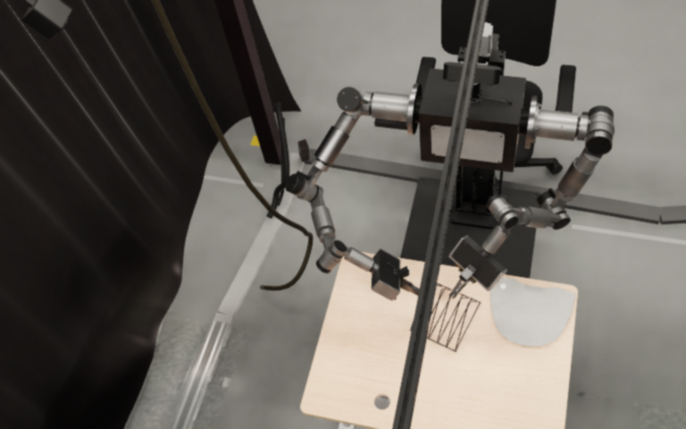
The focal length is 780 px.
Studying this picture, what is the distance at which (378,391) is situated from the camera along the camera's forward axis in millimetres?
2451

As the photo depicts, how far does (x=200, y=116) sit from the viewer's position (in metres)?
3.778

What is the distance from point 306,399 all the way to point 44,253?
3.337 ft

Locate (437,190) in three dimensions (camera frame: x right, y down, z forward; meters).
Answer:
(0.388, -0.097, 3.223)

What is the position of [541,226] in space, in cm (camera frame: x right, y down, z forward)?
(60.5, 3.7, 238.1)

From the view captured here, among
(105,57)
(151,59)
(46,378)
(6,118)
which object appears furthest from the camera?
(151,59)

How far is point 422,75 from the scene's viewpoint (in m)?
3.080

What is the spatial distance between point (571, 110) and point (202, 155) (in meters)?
1.783

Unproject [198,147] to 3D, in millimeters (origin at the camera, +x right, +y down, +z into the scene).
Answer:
(-699, -327, 3790)

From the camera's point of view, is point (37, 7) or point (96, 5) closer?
point (37, 7)

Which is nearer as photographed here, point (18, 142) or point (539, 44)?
point (18, 142)

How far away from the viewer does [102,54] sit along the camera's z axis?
3004 mm

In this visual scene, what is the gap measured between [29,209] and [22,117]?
296mm

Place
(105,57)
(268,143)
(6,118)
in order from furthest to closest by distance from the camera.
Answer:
(268,143) → (105,57) → (6,118)

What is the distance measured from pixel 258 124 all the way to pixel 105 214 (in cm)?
84.5

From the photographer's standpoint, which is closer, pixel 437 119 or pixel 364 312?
pixel 437 119

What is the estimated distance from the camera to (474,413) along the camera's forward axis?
2.379 metres

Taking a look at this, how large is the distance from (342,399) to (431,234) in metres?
1.428

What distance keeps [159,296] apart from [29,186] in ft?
3.217

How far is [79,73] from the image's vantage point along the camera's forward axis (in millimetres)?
2822

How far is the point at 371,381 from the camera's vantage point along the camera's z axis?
2471mm

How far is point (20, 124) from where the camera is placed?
249.0 cm

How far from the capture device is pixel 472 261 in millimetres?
2342
